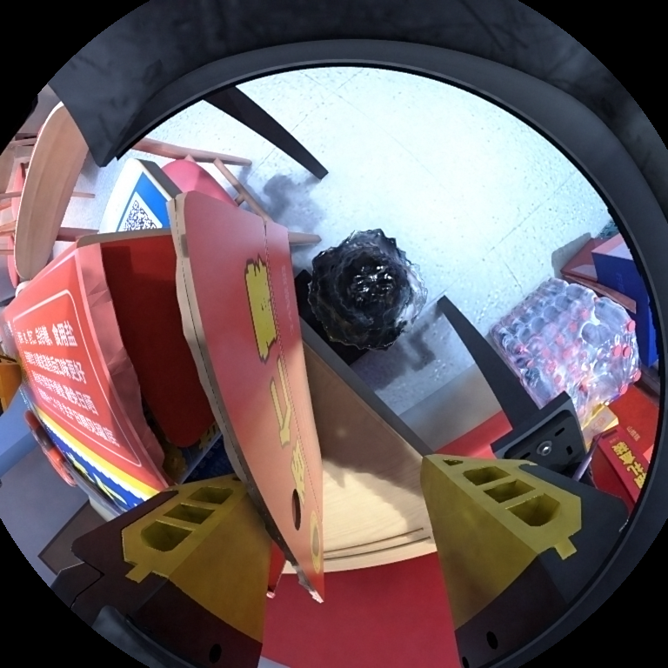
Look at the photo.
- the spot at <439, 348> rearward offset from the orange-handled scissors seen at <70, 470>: 80.6 cm
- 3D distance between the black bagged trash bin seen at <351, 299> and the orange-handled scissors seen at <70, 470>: 84.0 cm
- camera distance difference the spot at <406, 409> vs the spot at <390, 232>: 22.1 cm
